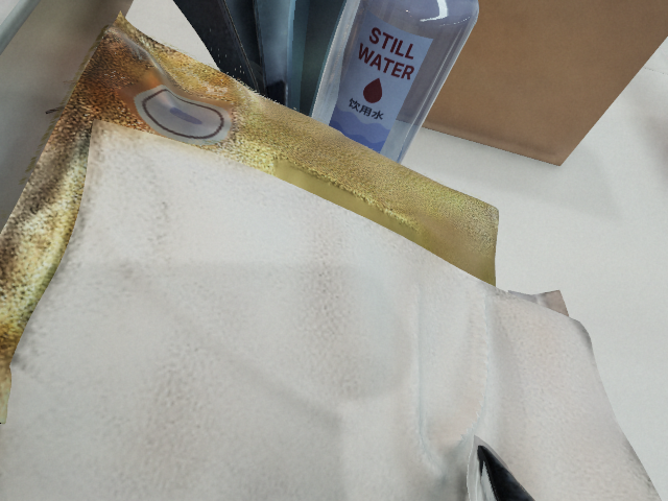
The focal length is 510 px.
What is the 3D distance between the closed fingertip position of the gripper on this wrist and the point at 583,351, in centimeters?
7.8

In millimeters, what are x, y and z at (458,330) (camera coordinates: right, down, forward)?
(30, 19, 123)

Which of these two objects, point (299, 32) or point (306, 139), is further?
point (299, 32)

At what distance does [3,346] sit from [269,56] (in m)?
0.110

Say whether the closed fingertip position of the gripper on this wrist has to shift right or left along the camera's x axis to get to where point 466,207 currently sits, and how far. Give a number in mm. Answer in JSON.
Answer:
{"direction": "right", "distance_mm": 53}

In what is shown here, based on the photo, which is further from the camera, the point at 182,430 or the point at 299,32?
the point at 299,32

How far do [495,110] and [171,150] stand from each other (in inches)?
16.97

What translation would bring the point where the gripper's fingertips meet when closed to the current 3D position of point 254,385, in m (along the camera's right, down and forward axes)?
(-0.004, -0.021, -0.013)

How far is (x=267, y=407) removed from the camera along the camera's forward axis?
0.091 metres

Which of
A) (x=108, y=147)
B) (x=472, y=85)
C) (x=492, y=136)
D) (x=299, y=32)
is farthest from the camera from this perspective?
(x=492, y=136)

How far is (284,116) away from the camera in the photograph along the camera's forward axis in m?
0.137

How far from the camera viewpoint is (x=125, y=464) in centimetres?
8.2

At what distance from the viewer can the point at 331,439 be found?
0.096m

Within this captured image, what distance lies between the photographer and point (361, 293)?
10.6cm

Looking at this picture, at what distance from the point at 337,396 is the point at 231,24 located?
0.117 m

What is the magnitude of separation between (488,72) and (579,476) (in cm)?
40.2

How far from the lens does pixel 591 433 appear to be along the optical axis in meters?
0.116

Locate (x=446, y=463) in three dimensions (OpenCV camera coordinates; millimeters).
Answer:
(23, 44, 105)

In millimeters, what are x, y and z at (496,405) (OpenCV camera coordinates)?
(37, 36, 119)

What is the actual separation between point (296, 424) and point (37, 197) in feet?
0.206

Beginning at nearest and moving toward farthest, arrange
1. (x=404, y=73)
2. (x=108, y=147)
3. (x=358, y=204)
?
(x=108, y=147) < (x=358, y=204) < (x=404, y=73)

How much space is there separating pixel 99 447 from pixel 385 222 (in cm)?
8.4

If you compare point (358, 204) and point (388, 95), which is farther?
point (388, 95)

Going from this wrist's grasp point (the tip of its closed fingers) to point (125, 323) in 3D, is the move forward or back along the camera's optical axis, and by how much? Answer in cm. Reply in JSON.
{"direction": "back", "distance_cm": 1.9}

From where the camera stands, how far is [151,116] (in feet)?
0.368

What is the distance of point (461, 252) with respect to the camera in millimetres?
154

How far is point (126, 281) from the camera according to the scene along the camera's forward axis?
89 mm
